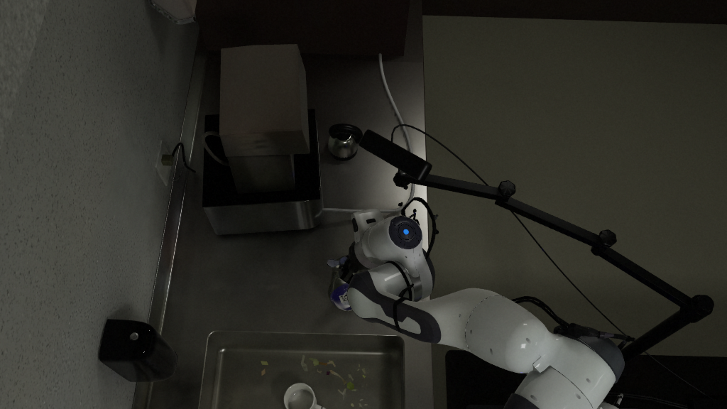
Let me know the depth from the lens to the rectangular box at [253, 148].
1.53m

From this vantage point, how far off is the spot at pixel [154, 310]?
1.70m

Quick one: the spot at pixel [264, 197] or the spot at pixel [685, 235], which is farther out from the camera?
the spot at pixel [685, 235]

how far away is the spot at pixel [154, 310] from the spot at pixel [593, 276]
1.88m

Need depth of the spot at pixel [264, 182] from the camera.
1.68m

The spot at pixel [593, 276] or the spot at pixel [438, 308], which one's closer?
the spot at pixel [438, 308]

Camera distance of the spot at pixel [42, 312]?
1.10m

